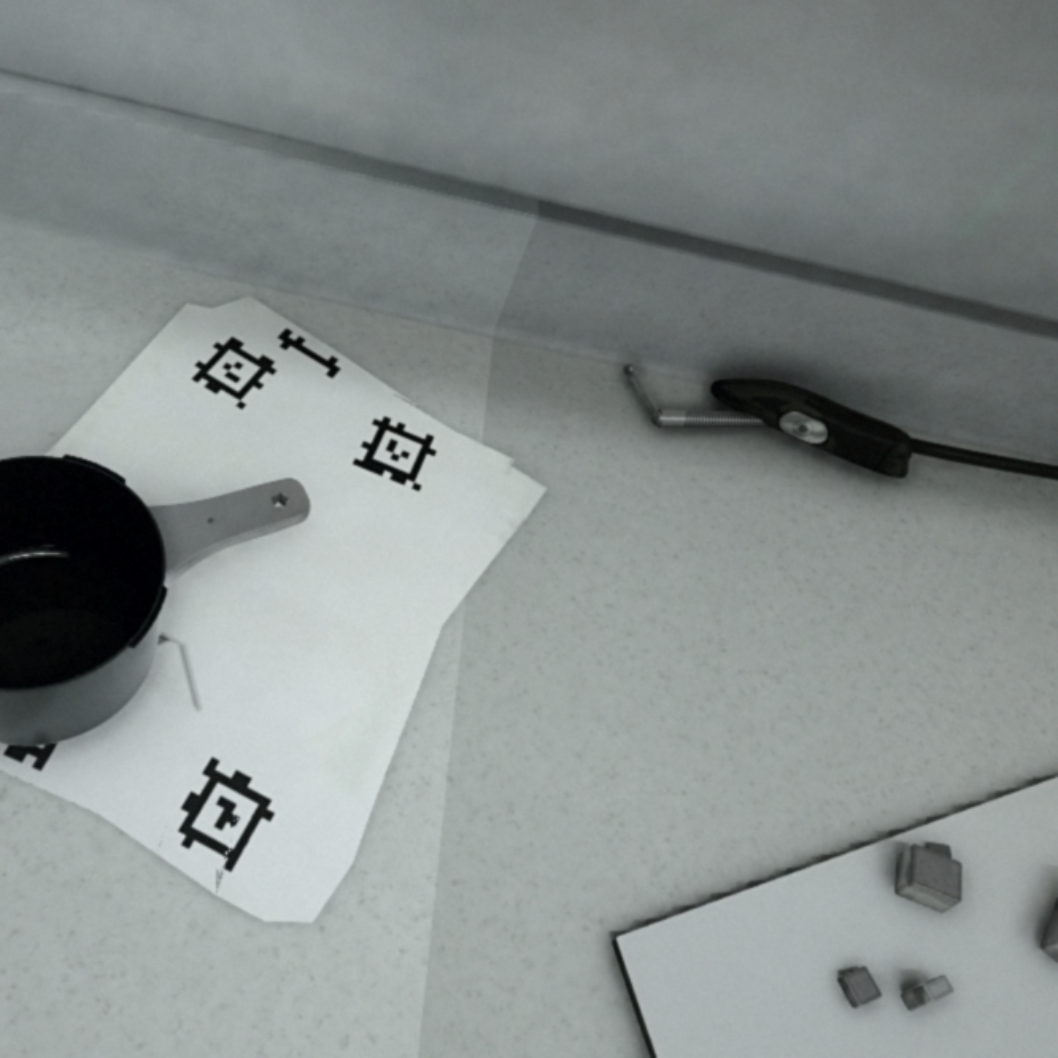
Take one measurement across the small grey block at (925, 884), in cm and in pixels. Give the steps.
Physical size: about 2.6 cm
Edges: (918, 903), (938, 853)
Size in pixels = sqrt((938 - 918)^2 + (903 - 853)^2) = 54 px
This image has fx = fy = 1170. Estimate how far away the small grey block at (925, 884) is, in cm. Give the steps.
Distance = focal length * physical size / size in pixels = 1170 * 2.6 / 54 = 56.3 cm
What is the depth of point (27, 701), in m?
0.478
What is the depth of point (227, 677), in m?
0.570
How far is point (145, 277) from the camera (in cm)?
70.0
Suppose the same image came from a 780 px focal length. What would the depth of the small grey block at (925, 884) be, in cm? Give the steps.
Distance = focal length * physical size / size in pixels = 780 * 2.6 / 54 = 37.6 cm
